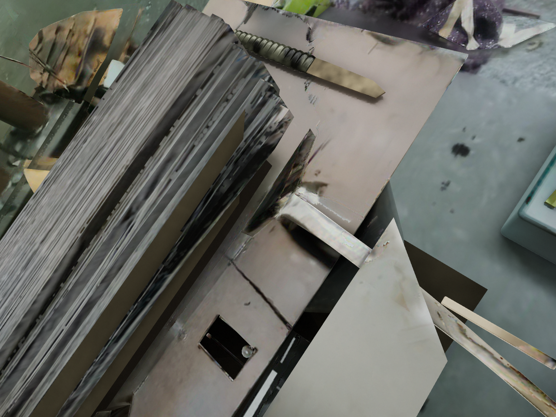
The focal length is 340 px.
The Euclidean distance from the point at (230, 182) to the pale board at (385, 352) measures 0.136 metres.
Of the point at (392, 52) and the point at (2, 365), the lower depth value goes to the point at (2, 365).
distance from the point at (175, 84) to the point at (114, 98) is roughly 0.049 metres
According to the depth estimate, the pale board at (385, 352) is 0.192 metres from the camera.
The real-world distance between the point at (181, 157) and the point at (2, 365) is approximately 0.162 metres.
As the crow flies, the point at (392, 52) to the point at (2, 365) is 0.340 metres.
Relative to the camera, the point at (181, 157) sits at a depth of 0.210 metres.
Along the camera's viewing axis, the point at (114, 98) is 0.220 metres out.
